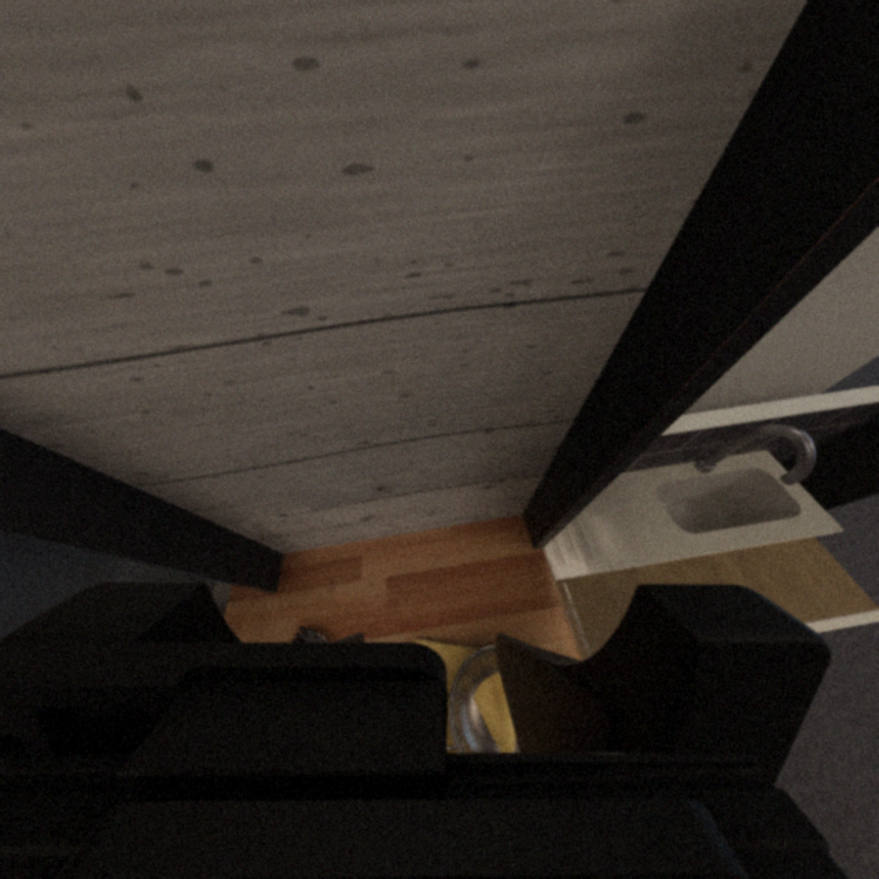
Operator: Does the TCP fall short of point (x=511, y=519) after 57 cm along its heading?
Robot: No.
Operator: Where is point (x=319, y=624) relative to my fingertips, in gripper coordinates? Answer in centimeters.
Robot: 13.3 cm left / 15.6 cm down / 15.2 cm forward.
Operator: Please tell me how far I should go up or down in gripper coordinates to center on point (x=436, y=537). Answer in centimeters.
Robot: 8.8 cm down.
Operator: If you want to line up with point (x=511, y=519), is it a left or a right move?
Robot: Right.
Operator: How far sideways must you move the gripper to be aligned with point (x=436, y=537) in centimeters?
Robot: 0.2 cm right.
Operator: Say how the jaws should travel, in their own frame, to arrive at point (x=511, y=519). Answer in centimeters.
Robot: 10.4 cm right / 6.9 cm down / 23.0 cm forward.
